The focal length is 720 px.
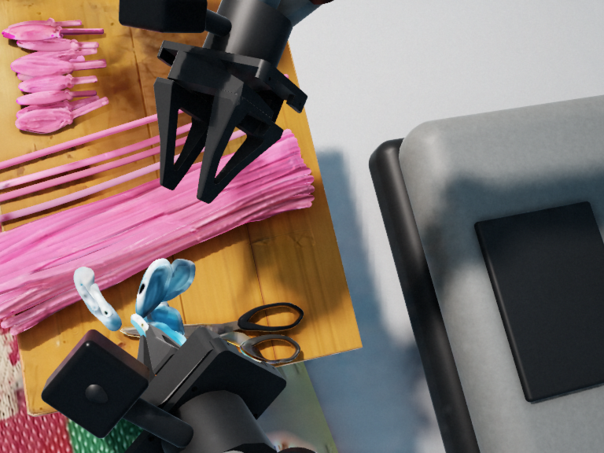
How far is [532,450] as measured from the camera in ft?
2.48

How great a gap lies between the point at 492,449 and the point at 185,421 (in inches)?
18.53

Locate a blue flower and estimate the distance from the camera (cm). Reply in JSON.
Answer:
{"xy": [154, 306], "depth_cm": 53.2}

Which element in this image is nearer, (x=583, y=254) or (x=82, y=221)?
(x=82, y=221)

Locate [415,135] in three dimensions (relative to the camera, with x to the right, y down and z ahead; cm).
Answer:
(13.2, -10.6, 84.2)

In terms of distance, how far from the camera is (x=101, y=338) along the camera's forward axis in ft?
1.24

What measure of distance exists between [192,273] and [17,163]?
204 mm

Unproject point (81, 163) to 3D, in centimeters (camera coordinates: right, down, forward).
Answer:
(-20.1, -5.8, 64.4)

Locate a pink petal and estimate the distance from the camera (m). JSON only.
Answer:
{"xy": [46, 97], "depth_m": 0.648}

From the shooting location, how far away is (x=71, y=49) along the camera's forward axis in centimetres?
66.7

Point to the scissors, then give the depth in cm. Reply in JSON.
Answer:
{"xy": [221, 329], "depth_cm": 63.7}

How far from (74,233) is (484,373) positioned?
457 millimetres

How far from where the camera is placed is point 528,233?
0.81 m

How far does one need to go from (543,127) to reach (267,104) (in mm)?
470

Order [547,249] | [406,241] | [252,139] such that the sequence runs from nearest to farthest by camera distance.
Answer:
[252,139] < [547,249] < [406,241]

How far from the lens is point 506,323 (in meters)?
0.78

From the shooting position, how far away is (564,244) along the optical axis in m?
0.82

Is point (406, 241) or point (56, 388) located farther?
point (406, 241)

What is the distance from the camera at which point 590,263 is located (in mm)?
820

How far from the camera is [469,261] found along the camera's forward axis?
0.80 metres
